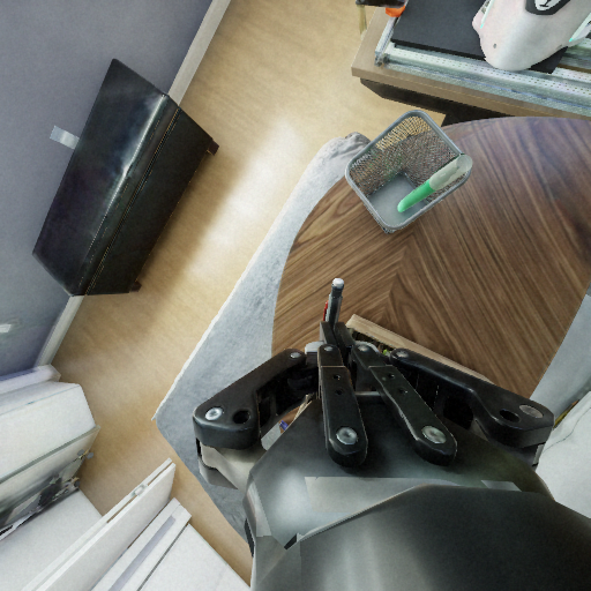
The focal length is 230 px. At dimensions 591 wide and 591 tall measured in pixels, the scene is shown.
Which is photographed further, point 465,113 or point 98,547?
point 98,547

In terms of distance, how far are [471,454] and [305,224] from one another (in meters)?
0.37

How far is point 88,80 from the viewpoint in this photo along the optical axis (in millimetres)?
1182

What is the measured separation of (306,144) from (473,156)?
1233 mm

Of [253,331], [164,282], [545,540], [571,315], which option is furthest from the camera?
[164,282]

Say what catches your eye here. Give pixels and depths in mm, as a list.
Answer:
- bench [147,164]: 1210 mm
- green highlighter [421,193]: 279 mm
- propelling pencil [335,297]: 148 mm
- mesh basket [376,201]: 358 mm

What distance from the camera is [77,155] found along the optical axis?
125.4 centimetres

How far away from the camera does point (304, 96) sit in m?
1.32

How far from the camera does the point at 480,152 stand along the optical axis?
0.32 metres

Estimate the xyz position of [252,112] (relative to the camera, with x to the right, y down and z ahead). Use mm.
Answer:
(-265, -1119, 1420)

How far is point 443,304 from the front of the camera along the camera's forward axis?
33.7 centimetres

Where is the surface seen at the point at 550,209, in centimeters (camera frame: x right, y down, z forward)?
(32.7, -11.1, 29.9)

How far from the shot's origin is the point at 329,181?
0.85 metres

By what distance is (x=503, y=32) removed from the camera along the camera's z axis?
0.40 metres

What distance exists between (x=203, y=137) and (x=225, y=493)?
186.2 centimetres

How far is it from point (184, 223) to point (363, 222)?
1.56 m

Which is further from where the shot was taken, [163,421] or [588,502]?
[163,421]

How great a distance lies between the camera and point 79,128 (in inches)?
49.95
